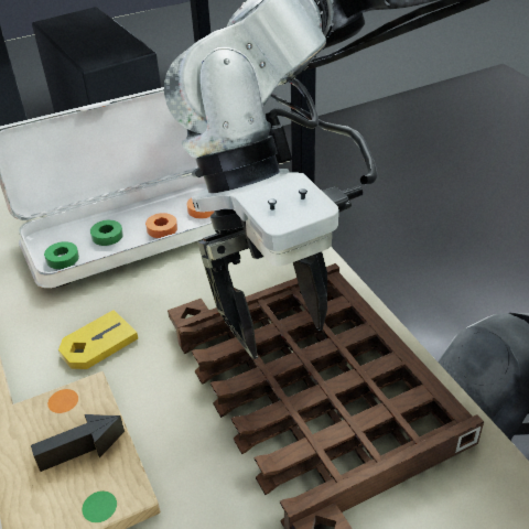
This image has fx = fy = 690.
1. Longest visible extent of the tag? I need it in centimetres. Answer in a sentence.
Physically, the tag is about 6 cm in length.
2. What is the direct line distance between the orange ring at (158, 230) and the tag at (105, 339)? I need it in centimetres. Answer in a sentence.
As the crow flies, the orange ring at (158, 230) to the tag at (105, 339) is 14 cm.
